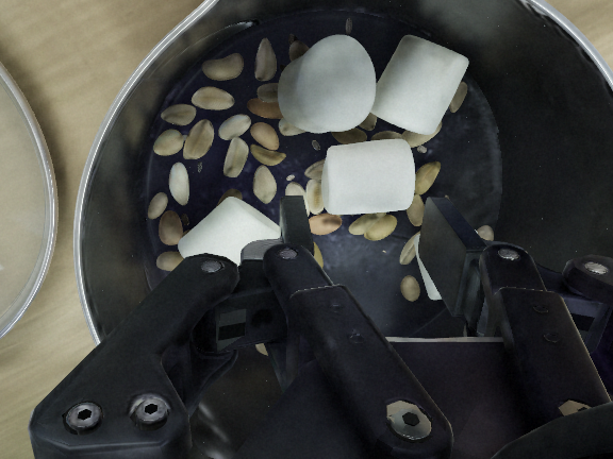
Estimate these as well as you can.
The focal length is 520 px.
Input: Does the camera see the marshmallow @ (377, 183) at a greater distance than pixel (155, 294)?
Output: Yes
Input: The marshmallow @ (377, 183) is how far from the single peanut @ (169, 138)? Measure in cm.
Output: 8.2 cm
Input: Where along the depth axis is the single peanut @ (169, 138), counting from the camera? Measure in cm.
Output: 20.0 cm
Input: Is the camera closer to pixel (300, 278) than to pixel (393, 407)?
Output: No
Input: Is pixel (298, 455) at a shallower depth than pixel (510, 250)?
Output: Yes
